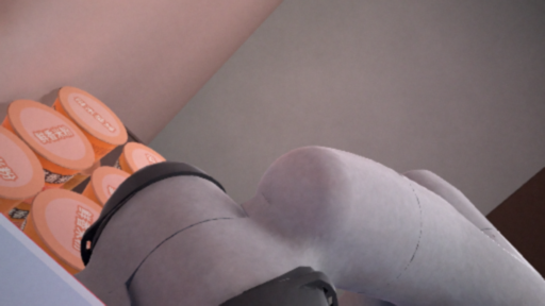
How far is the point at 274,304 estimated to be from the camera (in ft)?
0.995

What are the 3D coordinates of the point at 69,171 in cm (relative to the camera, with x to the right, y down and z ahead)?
(-29.8, 2.7, 77.1)

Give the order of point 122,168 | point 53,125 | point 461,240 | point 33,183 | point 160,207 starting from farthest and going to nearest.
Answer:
point 122,168
point 53,125
point 33,183
point 461,240
point 160,207

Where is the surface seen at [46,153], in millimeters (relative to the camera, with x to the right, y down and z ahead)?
(-318, 1, 736)

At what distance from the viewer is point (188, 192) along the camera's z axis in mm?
379

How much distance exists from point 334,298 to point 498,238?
0.897 ft

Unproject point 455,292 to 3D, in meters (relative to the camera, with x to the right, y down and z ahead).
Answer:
(0.161, 0.123, 0.462)

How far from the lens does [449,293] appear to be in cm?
46.0

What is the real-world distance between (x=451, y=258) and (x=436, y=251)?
0.026 meters

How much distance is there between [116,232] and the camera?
0.373 meters

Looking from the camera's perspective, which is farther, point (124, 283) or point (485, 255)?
point (485, 255)

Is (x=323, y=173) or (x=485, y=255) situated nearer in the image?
(x=323, y=173)

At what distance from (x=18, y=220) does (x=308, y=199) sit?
0.602 metres

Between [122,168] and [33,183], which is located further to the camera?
[122,168]

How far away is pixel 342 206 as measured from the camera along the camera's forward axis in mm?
357

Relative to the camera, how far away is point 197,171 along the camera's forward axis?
1.358 feet

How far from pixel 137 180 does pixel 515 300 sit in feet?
1.156

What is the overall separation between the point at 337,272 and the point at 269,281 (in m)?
0.076

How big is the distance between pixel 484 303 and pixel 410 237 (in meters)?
0.134

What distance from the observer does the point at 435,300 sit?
1.516 feet

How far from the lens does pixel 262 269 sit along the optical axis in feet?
1.062

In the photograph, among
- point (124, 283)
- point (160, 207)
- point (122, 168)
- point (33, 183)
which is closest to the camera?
point (124, 283)

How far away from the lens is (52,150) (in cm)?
75.4
